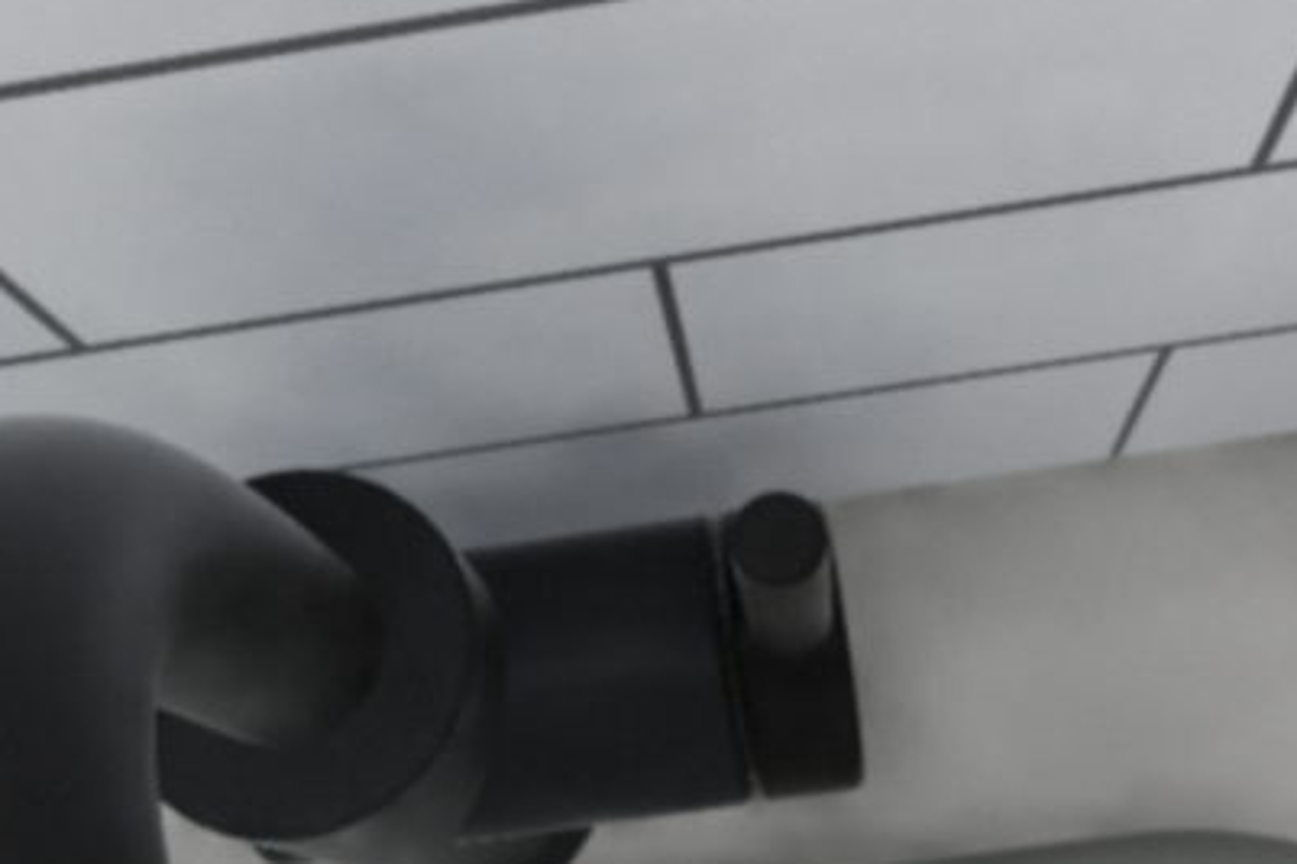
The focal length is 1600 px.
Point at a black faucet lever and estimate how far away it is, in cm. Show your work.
Pixel: (794, 703)
Edge pixels: (734, 652), (847, 636)
Span in the image = sqrt((847 - 734)**2 + (652 - 636)**2) = 114 px
Actual span ~ 1.0 cm
Depth = focal length * actual span / span in the image = 1600 * 1.0 / 114 = 14.0 cm
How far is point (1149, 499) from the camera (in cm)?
19.8
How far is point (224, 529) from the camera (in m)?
0.095
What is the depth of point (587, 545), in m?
0.153
